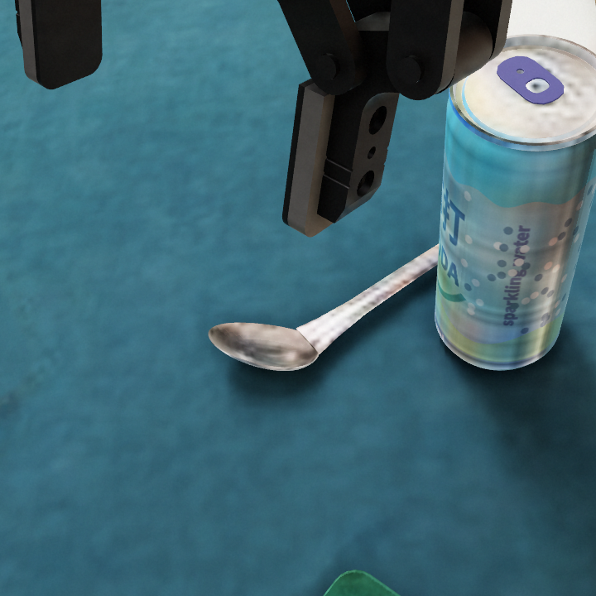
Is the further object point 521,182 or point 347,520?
point 347,520

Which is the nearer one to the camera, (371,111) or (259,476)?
(371,111)

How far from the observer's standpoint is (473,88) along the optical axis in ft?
1.032

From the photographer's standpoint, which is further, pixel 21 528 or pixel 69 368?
pixel 69 368

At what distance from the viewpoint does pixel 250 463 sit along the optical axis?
1.284 ft

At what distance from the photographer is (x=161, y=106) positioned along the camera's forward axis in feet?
1.722

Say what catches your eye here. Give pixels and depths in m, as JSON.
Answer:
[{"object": "blue drink can", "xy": [506, 159], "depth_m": 0.303}, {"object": "metal soup spoon", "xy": [266, 346], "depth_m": 0.421}]

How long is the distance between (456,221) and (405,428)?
0.098 metres

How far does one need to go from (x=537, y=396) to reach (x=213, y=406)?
139mm

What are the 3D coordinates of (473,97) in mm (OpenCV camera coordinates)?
(58, -66, 312)

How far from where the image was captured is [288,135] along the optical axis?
0.503m

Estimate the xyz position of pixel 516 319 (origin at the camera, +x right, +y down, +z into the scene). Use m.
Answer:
(0.086, 0.008, 0.371)

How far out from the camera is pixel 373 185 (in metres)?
0.212

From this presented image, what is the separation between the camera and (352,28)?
0.180 m

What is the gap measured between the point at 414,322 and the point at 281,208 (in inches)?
3.75

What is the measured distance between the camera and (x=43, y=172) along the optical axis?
50.2 centimetres

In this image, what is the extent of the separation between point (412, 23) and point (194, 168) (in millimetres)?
336

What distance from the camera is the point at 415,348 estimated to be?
417 mm
